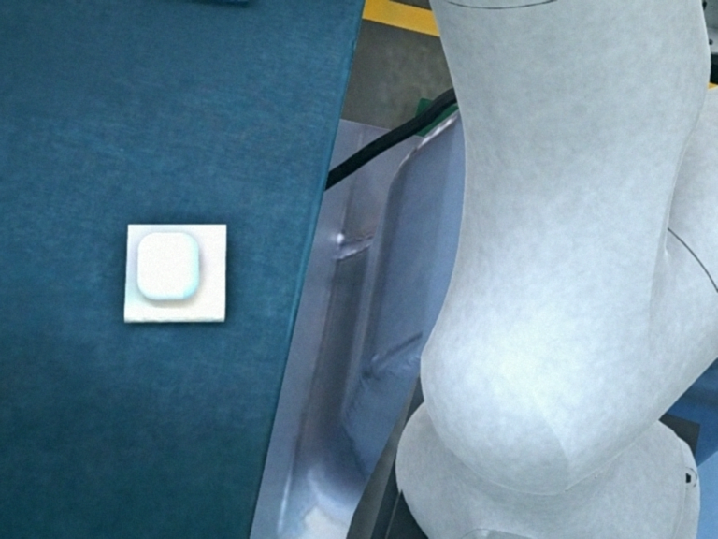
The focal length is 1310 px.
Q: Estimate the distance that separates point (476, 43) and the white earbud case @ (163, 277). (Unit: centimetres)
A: approximately 49.7 centimetres
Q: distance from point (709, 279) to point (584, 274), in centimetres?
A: approximately 7.9 centimetres
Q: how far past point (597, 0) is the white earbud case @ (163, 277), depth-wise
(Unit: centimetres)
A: approximately 47.5 centimetres
